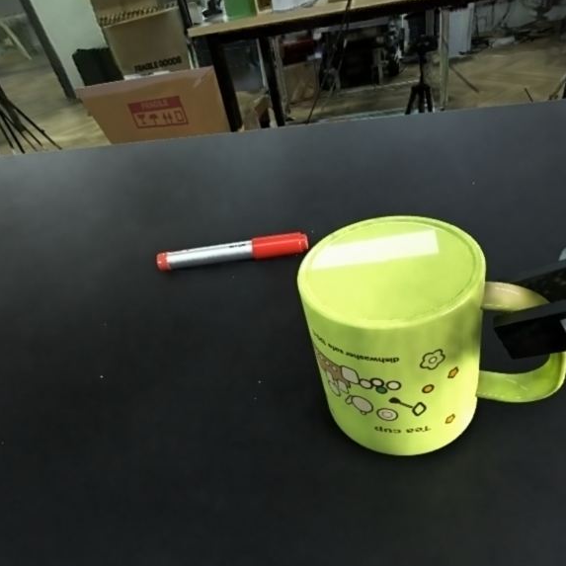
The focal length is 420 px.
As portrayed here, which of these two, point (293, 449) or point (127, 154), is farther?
point (127, 154)

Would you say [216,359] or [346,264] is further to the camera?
[216,359]

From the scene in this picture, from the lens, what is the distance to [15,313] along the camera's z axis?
390 millimetres

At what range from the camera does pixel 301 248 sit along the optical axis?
370 millimetres

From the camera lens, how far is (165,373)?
0.969ft

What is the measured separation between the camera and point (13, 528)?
8.95 inches

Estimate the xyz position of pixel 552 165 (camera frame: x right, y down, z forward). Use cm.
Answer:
(27.4, -11.9, 41.7)

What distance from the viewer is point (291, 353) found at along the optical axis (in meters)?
0.287

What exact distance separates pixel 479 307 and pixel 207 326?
210mm

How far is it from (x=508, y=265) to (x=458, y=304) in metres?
0.190

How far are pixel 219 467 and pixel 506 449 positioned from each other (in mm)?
153

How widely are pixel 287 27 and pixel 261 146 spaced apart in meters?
0.941

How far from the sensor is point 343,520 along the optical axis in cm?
19.7

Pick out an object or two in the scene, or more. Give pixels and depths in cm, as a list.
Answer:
- marker [181,259]: 38.4 cm
- yellow green mug [403,290]: 17.3 cm

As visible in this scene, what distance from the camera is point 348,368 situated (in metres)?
0.183

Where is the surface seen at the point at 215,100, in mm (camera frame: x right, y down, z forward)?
(-242, -660, 1539)

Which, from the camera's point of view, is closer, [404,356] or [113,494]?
[404,356]

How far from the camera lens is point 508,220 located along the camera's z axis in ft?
1.177
